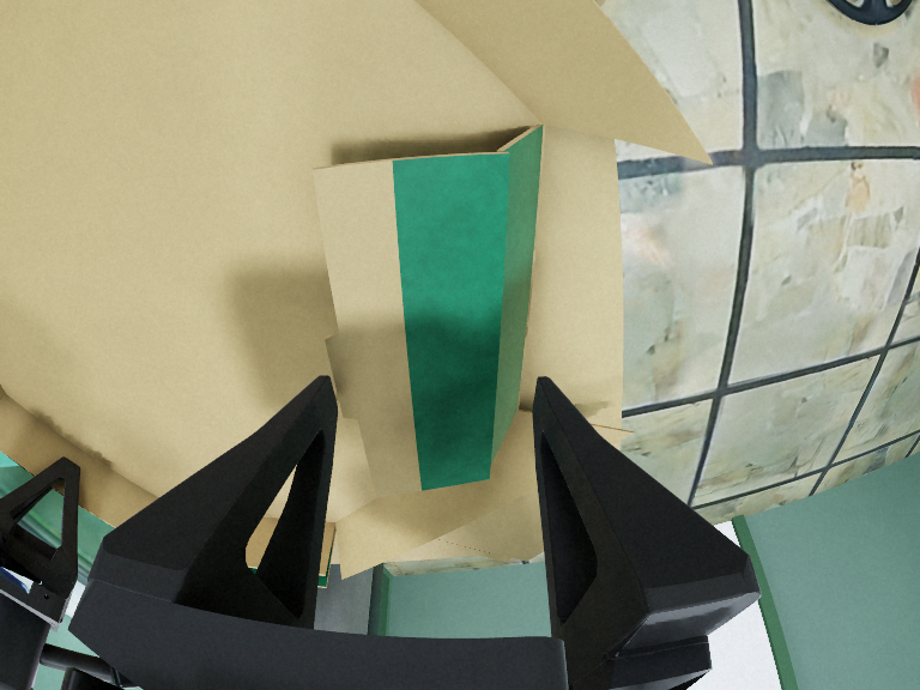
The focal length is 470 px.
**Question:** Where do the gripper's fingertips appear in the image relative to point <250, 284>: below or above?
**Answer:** below

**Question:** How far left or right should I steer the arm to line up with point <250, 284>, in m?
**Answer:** 0.070 meters left

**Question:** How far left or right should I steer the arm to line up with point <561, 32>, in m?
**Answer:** 0.033 meters right

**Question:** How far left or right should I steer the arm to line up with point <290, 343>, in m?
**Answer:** 0.060 meters left

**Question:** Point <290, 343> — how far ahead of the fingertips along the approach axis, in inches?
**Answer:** ~1.9 inches

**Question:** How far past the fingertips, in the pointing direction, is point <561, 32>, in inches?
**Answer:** ~1.5 inches

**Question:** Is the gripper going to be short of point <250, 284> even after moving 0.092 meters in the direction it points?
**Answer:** no

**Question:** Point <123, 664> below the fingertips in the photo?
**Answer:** yes

